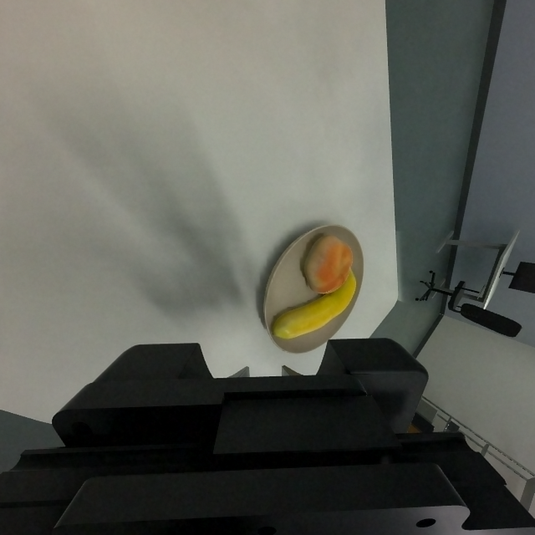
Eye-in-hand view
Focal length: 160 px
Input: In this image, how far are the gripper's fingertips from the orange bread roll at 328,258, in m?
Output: Around 0.161 meters, I'd say.
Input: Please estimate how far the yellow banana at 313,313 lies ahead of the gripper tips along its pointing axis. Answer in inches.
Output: 4.7 inches ahead.
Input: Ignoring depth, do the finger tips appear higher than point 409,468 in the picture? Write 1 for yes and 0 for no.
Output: 1.
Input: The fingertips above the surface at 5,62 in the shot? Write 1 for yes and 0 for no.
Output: 0.
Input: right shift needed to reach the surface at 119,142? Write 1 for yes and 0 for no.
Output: 0
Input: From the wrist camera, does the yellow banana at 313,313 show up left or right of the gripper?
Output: That's right.
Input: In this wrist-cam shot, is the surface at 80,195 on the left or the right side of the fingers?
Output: Pretty sure it's left.
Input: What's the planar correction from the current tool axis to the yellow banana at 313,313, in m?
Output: Shift 0.078 meters right and 0.025 meters down.
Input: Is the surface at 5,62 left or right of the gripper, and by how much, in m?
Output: Should be 0.156 meters left.
